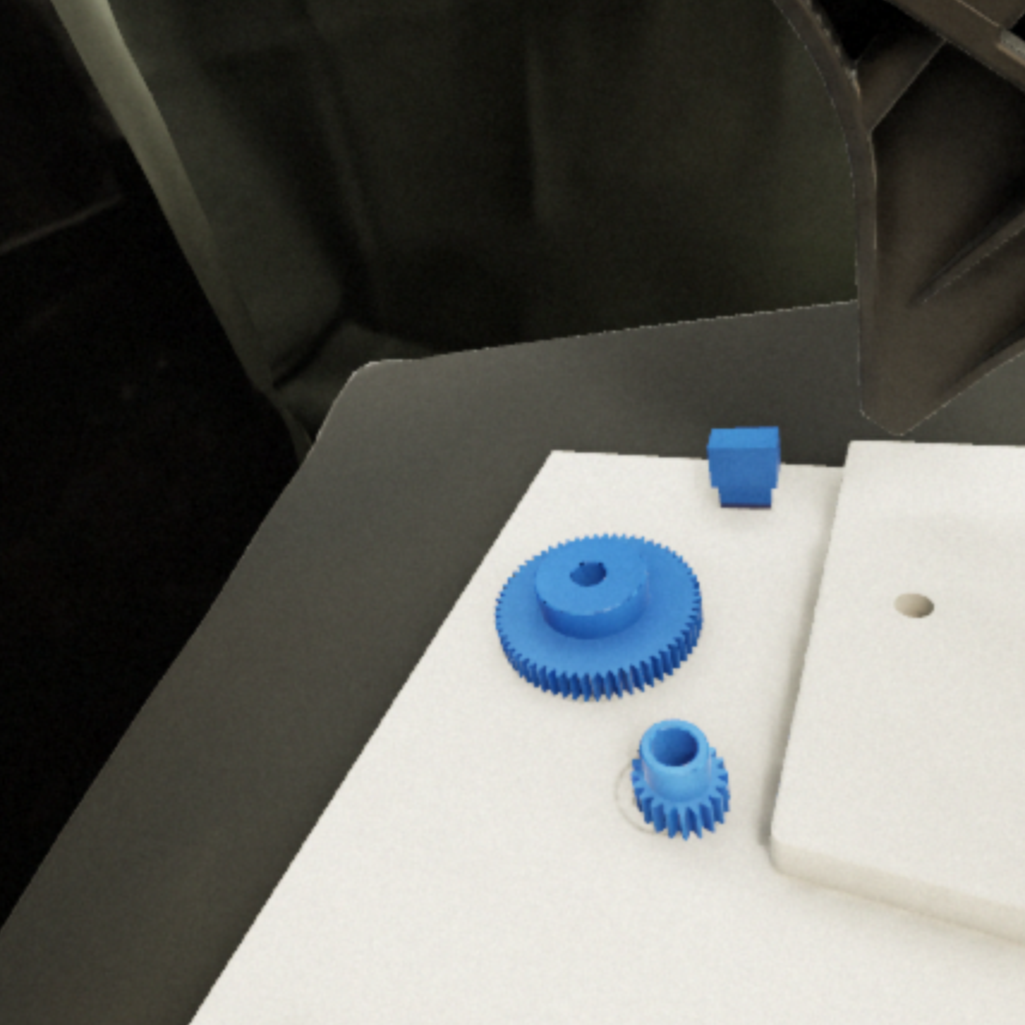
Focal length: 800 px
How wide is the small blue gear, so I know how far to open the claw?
Probably around 22 mm.
